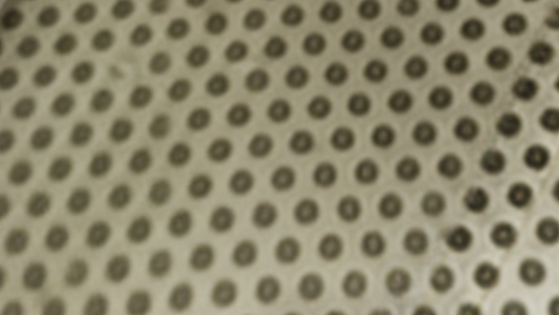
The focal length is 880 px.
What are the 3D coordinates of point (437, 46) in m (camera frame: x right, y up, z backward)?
(0.039, 0.028, -0.220)

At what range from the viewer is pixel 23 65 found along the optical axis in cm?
23.2

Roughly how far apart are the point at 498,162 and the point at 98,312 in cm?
9.9

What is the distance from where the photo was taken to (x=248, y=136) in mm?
215

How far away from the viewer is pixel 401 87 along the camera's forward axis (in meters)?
0.217

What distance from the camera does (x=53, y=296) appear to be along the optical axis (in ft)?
0.674

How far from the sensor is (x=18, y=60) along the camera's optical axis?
232 mm

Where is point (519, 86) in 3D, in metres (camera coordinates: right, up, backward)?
(0.058, 0.017, -0.213)

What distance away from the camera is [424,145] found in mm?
210

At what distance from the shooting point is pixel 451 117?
0.212 m

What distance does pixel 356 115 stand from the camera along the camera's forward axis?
0.215 meters

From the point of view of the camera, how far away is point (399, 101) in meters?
0.215

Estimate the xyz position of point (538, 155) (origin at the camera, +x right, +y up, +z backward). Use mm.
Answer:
(60, 0, -206)
